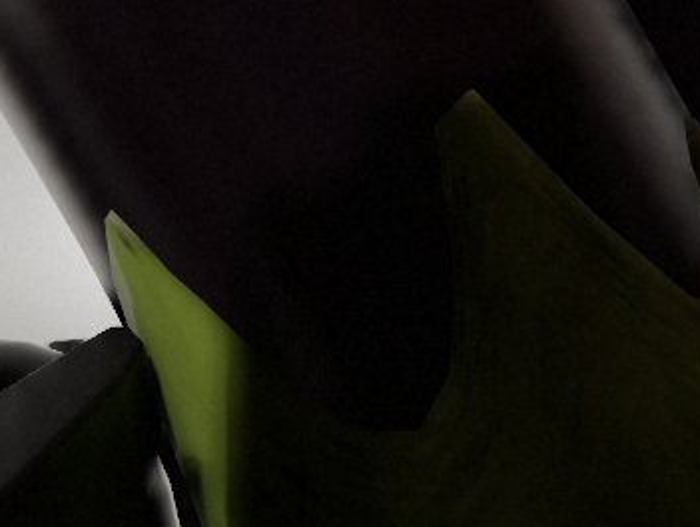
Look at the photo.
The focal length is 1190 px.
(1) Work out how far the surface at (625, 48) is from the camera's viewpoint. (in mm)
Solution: 103 millimetres.
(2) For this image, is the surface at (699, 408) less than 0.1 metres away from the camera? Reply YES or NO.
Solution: YES.
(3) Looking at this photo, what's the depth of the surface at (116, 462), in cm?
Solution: 9.4 centimetres.
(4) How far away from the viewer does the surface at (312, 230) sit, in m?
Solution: 0.090 metres.
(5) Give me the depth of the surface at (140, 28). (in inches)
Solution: 4.0 inches.
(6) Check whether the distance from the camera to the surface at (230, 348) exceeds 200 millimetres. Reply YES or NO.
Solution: NO.
